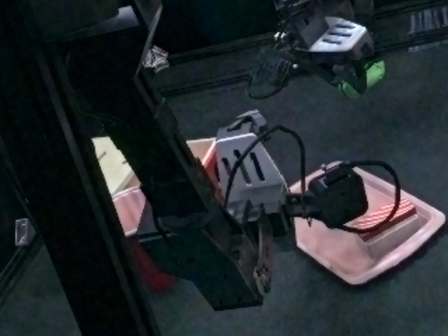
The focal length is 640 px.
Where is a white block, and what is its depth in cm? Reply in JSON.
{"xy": [410, 228], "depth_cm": 74.2}
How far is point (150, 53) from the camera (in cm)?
147.8
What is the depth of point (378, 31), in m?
1.30
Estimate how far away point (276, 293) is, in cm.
73.8
